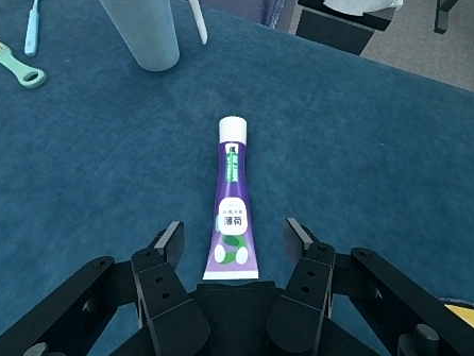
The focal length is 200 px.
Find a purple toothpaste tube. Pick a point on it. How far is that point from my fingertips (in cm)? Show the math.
Where the fingertips would meet: pixel (233, 234), depth ≈ 14.5 cm
Purple toothpaste tube: pixel (231, 226), depth ≈ 19.1 cm
Ahead = object depth - fingertip depth = 19.1 - 14.5 = 4.6 cm
Right of the fingertips ≈ -0.4 cm
Down from the fingertips ≈ 1.2 cm
Straight-line distance = √(ahead² + right² + down²) = √(4.6² + (-0.4)² + 1.2²) = 4.8 cm
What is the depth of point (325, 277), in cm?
7.1
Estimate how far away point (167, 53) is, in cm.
28.2
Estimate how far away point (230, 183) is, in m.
0.200
